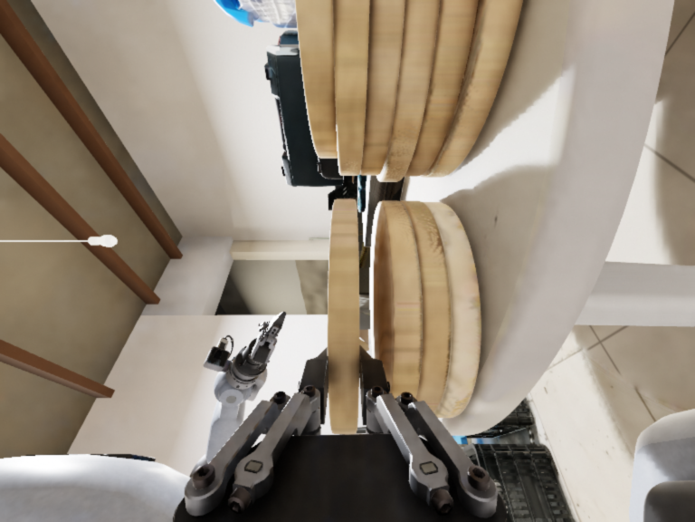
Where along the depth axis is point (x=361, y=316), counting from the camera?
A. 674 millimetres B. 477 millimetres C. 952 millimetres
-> A
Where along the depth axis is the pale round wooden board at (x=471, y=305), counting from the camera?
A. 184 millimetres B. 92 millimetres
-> A
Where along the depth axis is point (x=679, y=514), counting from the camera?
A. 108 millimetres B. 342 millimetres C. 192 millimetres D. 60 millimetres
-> B
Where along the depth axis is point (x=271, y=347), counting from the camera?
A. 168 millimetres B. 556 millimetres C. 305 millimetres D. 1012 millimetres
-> B
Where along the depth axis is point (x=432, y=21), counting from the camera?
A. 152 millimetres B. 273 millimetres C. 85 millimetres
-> A
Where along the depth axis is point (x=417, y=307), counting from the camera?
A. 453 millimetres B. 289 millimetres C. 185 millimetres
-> C
